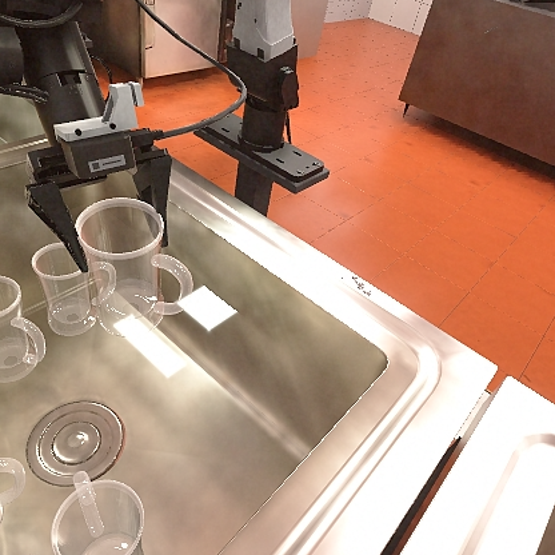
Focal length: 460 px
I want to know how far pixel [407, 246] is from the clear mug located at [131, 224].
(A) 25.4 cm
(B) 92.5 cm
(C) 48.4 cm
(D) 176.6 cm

D

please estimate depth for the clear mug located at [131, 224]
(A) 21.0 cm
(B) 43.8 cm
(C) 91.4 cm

B

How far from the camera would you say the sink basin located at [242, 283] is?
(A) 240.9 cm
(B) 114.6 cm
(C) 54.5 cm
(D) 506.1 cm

C

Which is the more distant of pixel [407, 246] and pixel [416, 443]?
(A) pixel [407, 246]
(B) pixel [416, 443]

A

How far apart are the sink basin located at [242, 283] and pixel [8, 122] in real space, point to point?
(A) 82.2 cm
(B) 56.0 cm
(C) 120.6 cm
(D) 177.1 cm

B

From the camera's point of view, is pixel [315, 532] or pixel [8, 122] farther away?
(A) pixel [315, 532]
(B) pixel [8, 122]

B

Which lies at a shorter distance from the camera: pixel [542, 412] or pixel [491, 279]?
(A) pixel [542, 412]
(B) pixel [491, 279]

A

